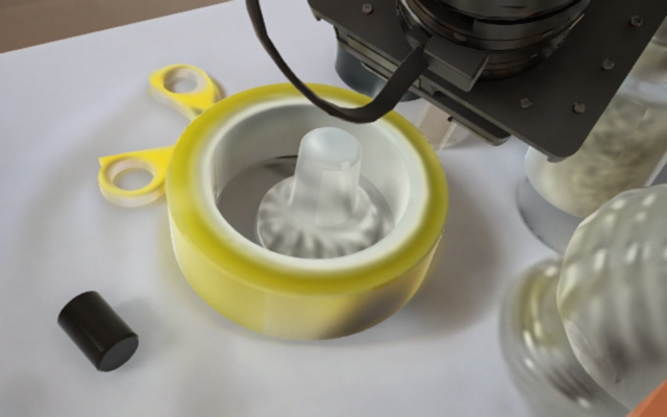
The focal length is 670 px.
Checking: how far is the yellow ring handle at 120,197 from the yellow tape roll at 399,148? Roughly is fine.
=> approximately 12 cm
For the yellow tape roll at 399,148 and pixel 664,223, whose distance to the camera is larger?
=> the yellow tape roll at 399,148
Distance from camera: which is greater, the black cap at 97,320 or the yellow ring handle at 120,197?
=> the yellow ring handle
I need to know: is pixel 369,81 nearer the camera than pixel 645,42 is? (yes/no)
=> no
